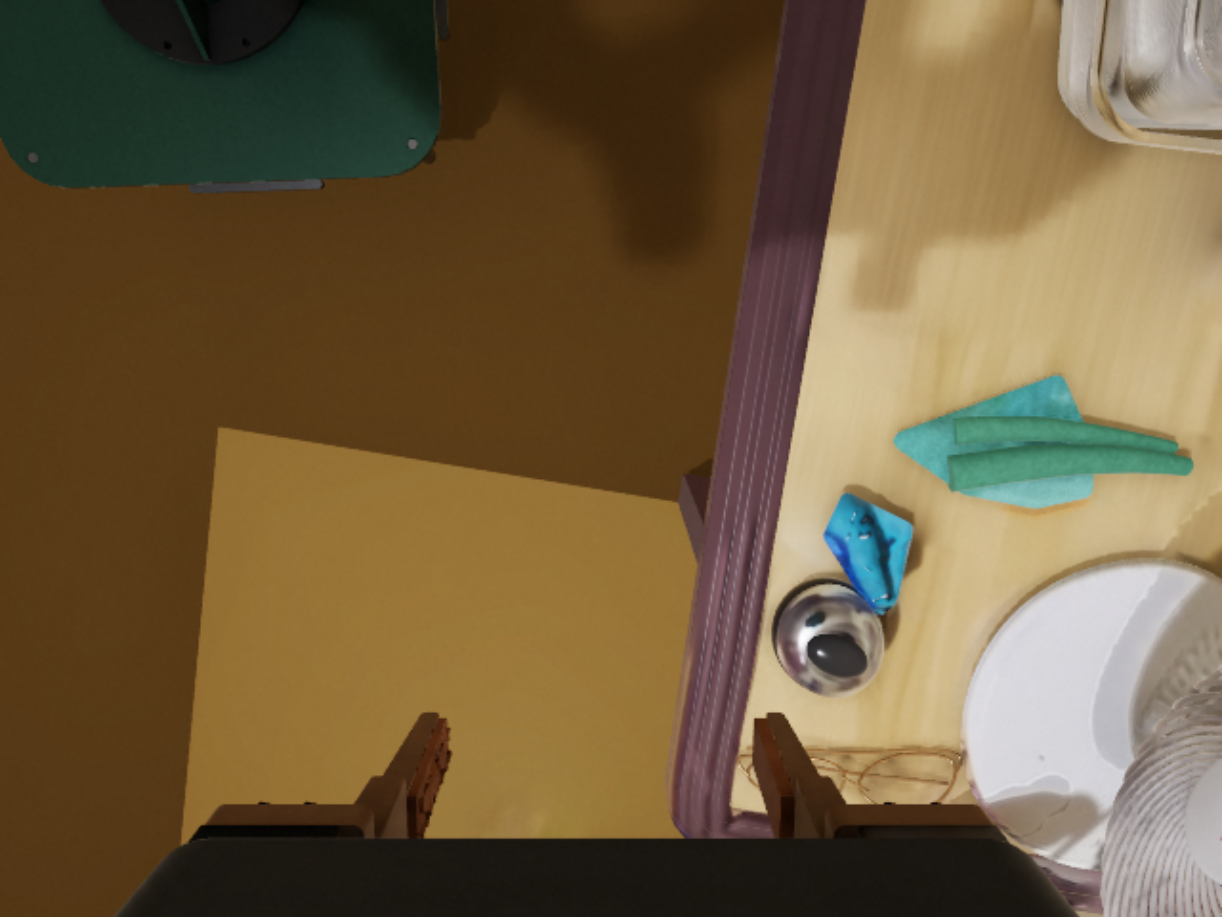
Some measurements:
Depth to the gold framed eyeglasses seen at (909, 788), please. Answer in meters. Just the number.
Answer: 0.600
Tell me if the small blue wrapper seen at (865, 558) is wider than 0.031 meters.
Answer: Yes
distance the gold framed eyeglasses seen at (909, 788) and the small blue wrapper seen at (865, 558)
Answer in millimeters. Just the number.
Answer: 166
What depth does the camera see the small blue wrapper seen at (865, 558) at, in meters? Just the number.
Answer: 0.562
